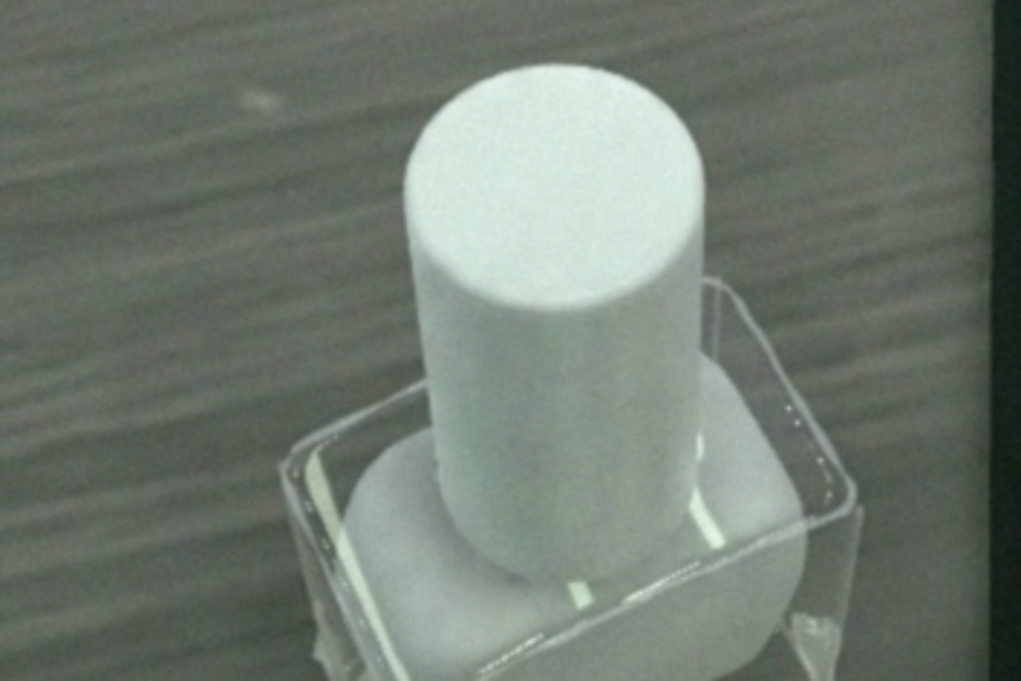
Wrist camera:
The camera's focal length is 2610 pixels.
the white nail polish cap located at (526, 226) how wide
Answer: ~1.5 centimetres
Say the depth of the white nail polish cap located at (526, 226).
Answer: ~13.4 centimetres
